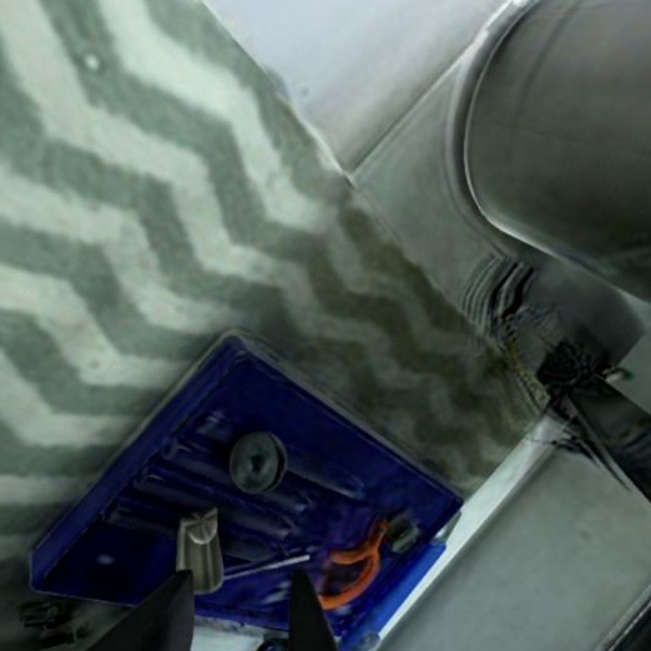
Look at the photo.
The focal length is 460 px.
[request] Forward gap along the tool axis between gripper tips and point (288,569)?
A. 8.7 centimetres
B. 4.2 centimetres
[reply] B
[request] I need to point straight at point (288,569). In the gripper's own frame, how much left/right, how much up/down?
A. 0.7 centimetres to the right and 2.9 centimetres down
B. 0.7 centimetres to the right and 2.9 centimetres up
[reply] A
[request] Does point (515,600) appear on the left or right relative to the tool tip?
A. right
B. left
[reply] A
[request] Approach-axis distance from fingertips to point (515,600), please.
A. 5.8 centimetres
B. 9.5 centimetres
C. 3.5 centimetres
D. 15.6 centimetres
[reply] B
